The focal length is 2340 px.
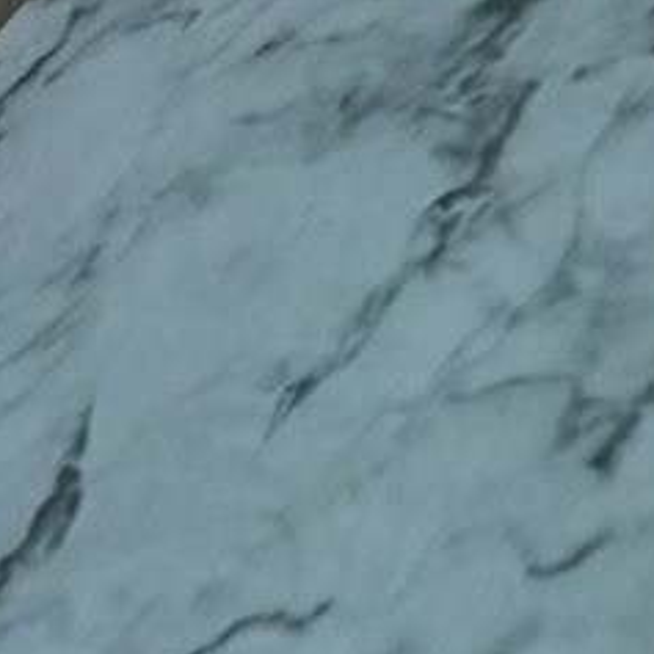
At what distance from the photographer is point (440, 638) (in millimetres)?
456

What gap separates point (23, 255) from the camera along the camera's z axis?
0.61 meters

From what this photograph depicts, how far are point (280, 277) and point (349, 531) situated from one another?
8.3 cm

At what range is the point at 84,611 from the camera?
51.3 cm

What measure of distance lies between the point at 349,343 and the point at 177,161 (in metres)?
0.10

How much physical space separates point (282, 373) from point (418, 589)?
7.8 cm

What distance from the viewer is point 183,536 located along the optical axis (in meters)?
0.51

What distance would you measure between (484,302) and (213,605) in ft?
0.29

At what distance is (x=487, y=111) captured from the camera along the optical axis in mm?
547

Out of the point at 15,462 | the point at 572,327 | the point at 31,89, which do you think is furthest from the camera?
the point at 31,89

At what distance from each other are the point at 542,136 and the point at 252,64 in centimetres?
10.5

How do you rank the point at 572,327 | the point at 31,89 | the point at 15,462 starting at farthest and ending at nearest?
the point at 31,89 > the point at 15,462 > the point at 572,327

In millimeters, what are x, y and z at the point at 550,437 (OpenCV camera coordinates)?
(45, 22, 473)

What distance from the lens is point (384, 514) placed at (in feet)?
1.59

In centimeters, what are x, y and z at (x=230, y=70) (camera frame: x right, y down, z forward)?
(-2.5, -6.7, 61.1)

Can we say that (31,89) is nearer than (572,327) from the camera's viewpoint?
No

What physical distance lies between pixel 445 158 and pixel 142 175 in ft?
0.31

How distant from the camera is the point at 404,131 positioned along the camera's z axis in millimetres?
558

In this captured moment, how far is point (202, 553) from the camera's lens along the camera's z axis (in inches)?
19.88

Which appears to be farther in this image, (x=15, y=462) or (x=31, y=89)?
(x=31, y=89)

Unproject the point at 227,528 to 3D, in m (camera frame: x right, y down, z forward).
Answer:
(-0.021, 0.043, 0.506)

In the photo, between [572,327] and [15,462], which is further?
[15,462]

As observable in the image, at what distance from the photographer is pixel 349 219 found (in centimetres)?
54.8
